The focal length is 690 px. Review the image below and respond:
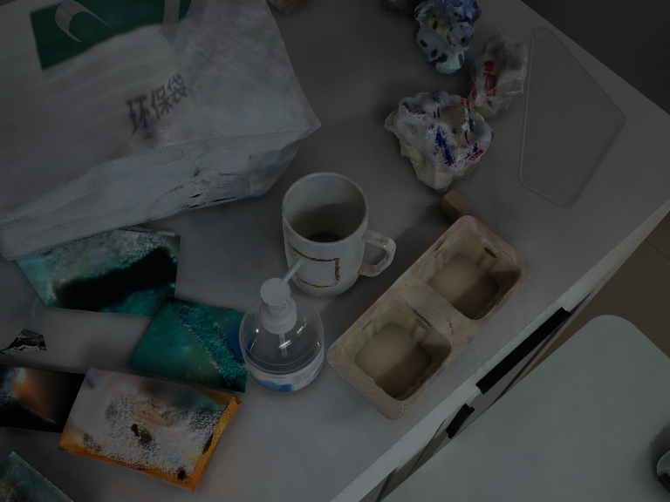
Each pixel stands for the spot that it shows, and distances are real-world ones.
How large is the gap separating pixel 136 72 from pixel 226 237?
20.6 cm

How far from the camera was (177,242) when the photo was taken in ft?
2.445

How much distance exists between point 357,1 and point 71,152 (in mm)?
487

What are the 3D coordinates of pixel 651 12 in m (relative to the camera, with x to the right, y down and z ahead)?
(0.769, -0.580, 1.688)

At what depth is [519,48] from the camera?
31.29 inches

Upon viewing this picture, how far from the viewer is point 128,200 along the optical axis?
636 millimetres

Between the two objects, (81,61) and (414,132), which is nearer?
(81,61)

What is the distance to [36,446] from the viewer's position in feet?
2.132

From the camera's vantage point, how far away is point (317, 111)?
82.9 centimetres

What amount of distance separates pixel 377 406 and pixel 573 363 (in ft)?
1.688

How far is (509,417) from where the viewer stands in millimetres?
994

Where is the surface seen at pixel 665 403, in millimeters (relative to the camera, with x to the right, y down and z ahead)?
(478, 220, 1005)

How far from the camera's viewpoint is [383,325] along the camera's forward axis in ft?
2.301

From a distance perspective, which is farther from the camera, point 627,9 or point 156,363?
point 627,9

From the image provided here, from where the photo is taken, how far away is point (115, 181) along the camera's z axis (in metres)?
0.579

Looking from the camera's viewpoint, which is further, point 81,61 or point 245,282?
point 245,282

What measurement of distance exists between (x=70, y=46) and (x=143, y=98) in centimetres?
9.0
